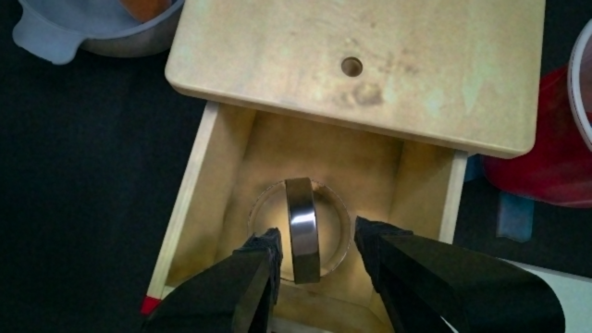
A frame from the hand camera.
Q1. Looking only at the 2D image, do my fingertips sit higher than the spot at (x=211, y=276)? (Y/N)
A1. Y

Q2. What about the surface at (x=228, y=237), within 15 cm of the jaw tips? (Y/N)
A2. Y

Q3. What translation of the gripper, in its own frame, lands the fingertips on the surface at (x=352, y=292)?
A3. right: 2.8 cm; down: 7.3 cm; forward: 3.7 cm

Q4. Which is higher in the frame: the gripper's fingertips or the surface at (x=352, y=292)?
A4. the gripper's fingertips

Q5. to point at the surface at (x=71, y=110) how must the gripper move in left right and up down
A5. left: 16.2 cm; up: 2.2 cm

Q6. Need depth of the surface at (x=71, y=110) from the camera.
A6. roughly 24.4 cm

